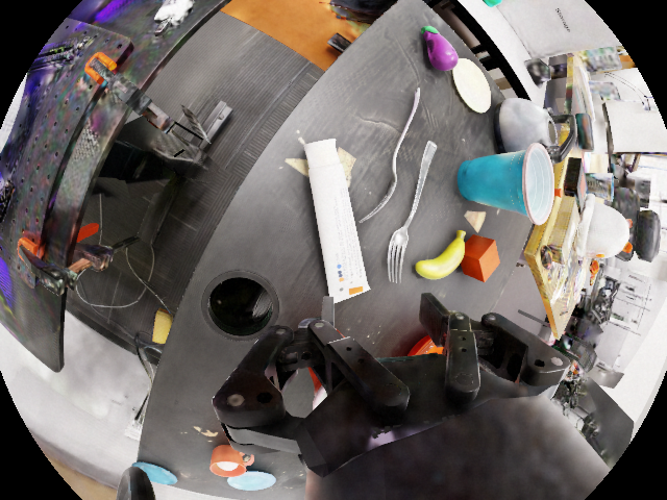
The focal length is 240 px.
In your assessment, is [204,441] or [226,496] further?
[226,496]

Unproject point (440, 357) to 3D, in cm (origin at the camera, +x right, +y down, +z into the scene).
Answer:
(4.4, 4.5, 8.8)

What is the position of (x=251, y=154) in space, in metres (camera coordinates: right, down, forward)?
(-0.323, -0.377, 0.879)

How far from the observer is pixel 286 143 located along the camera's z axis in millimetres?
227

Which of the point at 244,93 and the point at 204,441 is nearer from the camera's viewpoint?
the point at 204,441

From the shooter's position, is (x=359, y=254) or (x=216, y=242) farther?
(x=359, y=254)

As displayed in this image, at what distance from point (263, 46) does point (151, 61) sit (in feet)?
3.08

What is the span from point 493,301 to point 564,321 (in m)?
0.73

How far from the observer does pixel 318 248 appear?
263 mm

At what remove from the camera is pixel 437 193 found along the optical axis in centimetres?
30.2

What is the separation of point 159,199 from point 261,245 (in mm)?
753

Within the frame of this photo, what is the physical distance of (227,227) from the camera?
0.23 metres

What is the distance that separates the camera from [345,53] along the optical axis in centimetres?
22.0

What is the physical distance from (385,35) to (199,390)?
1.717ft

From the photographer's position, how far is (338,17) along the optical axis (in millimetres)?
815

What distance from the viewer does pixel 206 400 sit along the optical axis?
10.07 inches

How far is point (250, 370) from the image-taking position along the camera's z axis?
7.9cm
